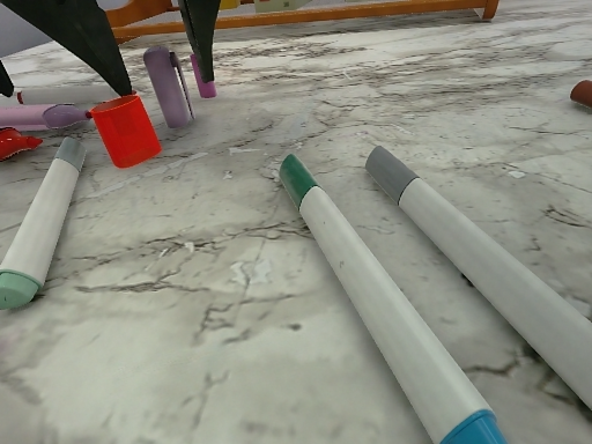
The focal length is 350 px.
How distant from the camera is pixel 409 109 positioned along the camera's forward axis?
0.682ft

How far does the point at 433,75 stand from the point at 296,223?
185 mm

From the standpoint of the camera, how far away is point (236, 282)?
113 mm

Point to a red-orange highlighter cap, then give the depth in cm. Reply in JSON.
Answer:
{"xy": [132, 145], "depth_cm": 18.4}

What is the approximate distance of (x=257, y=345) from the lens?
0.310 feet

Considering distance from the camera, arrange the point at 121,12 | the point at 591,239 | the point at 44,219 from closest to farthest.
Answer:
1. the point at 591,239
2. the point at 44,219
3. the point at 121,12

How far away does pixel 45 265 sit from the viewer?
0.408 feet

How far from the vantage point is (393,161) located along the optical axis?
0.138 m

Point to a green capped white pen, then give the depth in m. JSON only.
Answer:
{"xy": [416, 349], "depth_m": 0.076}

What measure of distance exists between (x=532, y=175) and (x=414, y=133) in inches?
2.35

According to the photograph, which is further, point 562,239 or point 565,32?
point 565,32

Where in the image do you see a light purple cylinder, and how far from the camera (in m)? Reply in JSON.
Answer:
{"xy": [174, 118], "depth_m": 0.221}

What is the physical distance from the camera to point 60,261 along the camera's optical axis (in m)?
0.132

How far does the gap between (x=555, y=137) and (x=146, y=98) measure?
27.8 centimetres

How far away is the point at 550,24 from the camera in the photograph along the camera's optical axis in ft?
1.067

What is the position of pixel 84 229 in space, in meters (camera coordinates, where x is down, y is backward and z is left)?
(0.003, -0.147, 0.089)

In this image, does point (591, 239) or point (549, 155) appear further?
point (549, 155)

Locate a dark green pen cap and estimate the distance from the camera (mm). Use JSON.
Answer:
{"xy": [297, 182], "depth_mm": 138}

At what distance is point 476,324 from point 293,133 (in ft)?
0.464

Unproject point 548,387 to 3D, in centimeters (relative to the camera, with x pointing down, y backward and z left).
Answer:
(3.7, -7.8, -5.6)

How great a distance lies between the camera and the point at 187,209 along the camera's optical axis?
15.0 cm
